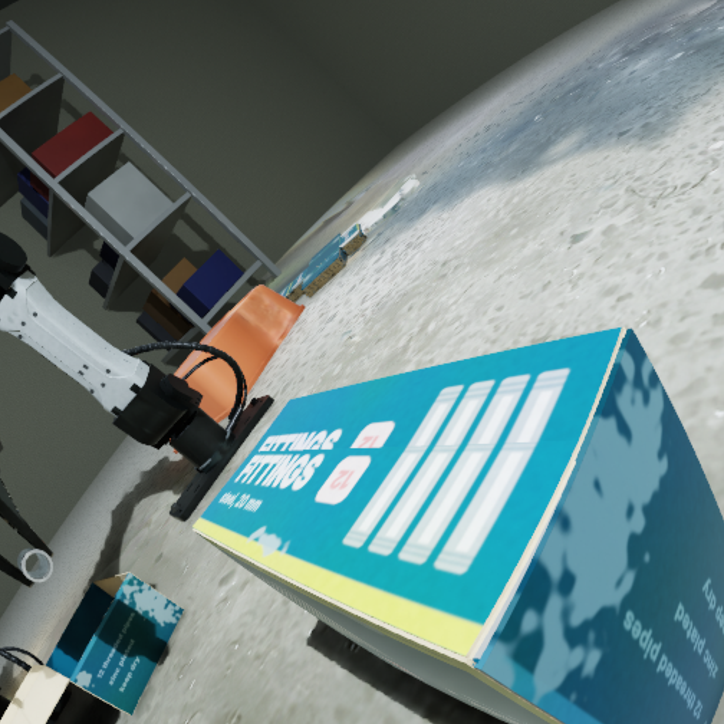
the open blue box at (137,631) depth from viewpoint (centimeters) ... 36.2
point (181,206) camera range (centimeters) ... 202.5
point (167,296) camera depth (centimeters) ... 187.8
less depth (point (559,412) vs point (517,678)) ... point (517,678)
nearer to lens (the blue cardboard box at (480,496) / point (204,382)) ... blue cardboard box at (480,496)
